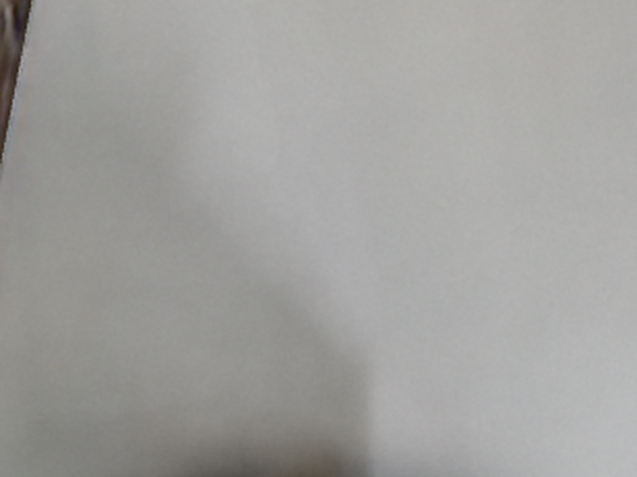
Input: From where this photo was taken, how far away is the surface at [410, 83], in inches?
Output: I'd estimate 3 in.
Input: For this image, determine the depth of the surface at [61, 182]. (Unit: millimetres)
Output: Roughly 84 mm.
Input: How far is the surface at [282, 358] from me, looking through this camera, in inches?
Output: Depth: 4 in.
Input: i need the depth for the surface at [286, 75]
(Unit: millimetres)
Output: Roughly 86 mm from the viewpoint.
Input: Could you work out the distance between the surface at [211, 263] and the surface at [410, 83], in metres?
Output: Roughly 0.04 m.
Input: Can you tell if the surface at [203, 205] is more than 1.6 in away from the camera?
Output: yep
